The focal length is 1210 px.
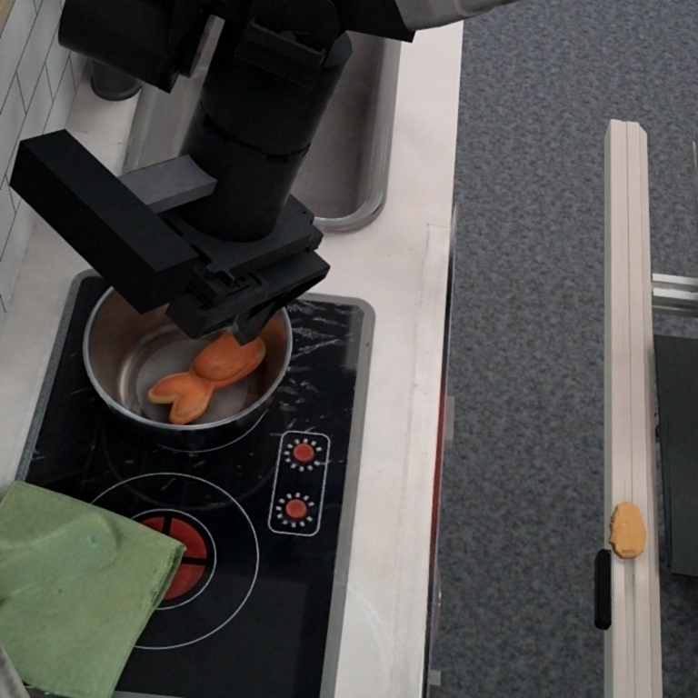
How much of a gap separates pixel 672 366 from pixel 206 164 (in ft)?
1.159

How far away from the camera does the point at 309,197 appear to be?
3.007 ft

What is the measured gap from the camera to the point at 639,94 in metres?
1.841

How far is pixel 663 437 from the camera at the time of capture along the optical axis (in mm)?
732

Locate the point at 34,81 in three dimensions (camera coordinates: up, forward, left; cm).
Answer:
(17.1, 77.0, 20.0)

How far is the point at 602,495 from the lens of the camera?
144.3 centimetres

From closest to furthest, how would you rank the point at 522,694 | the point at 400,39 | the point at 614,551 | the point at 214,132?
the point at 400,39 → the point at 214,132 → the point at 614,551 → the point at 522,694

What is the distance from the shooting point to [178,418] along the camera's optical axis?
0.702m

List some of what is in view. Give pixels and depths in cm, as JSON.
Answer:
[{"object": "orange toy", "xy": [226, 360], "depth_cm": 71.9}]

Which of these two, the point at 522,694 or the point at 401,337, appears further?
the point at 522,694

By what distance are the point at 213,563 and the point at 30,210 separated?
278mm

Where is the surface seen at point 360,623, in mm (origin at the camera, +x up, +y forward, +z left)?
(-150, 659, -6)

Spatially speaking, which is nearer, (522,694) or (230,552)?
(230,552)

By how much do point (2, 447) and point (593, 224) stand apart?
3.751 ft

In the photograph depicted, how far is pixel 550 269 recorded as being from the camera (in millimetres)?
1636

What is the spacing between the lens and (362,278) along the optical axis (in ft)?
2.608

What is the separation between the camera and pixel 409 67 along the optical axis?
0.912 metres

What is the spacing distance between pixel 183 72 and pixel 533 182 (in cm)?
123.8
